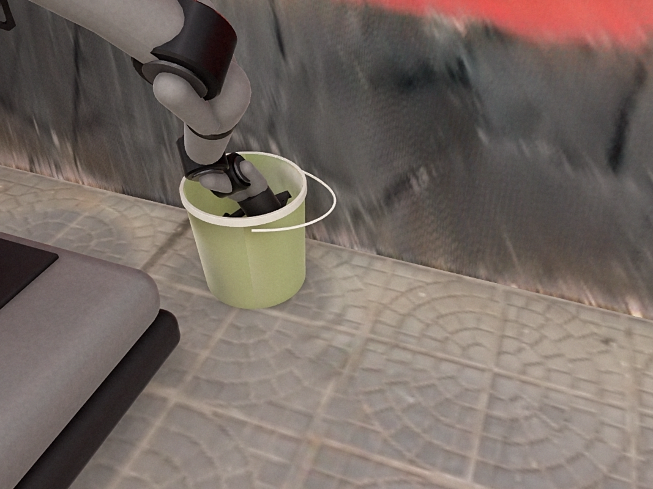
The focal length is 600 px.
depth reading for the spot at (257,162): 1034 millimeters
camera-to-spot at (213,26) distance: 563 millimeters
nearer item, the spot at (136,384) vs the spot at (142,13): the spot at (142,13)
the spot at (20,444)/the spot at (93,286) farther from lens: the spot at (93,286)
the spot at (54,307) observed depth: 740 millimeters
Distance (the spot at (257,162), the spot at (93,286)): 371 millimeters
